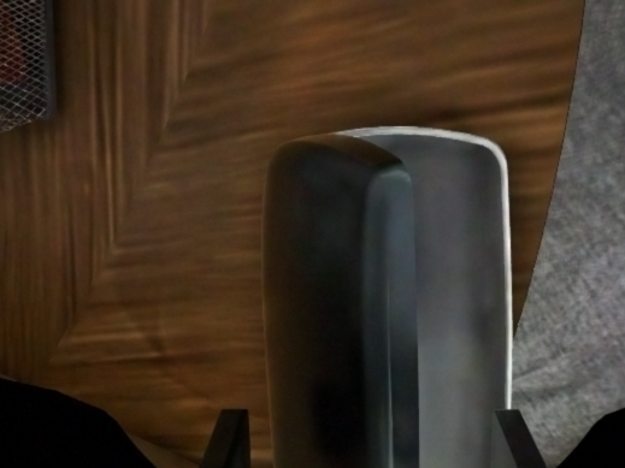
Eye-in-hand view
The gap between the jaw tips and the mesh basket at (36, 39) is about 17.9 centimetres.
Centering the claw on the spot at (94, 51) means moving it 9.5 centimetres to the left and 10.3 centimetres up.
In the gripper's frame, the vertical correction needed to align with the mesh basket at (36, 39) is 10.7 centimetres up.
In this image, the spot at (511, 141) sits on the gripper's right.
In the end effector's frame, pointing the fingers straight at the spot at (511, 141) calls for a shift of 4.0 centimetres to the right and 7.7 centimetres up.
